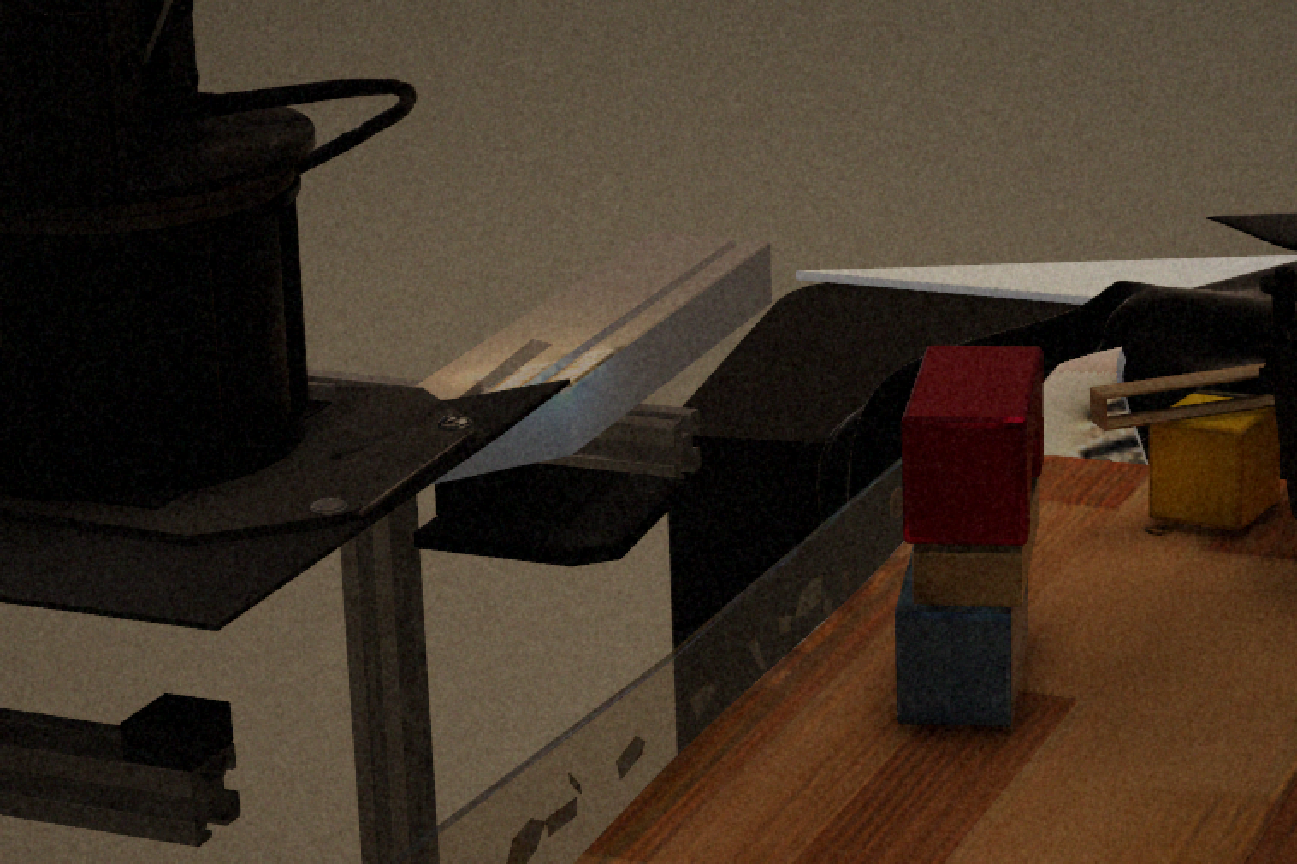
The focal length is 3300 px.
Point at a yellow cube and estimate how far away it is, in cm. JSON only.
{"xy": [1239, 478], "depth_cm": 89.2}
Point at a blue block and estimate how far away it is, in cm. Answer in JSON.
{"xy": [950, 652], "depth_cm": 76.8}
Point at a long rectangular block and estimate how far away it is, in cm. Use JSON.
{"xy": [1178, 414], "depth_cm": 90.3}
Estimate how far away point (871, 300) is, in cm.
132.0
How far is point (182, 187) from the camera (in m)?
0.781
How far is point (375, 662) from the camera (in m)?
1.118
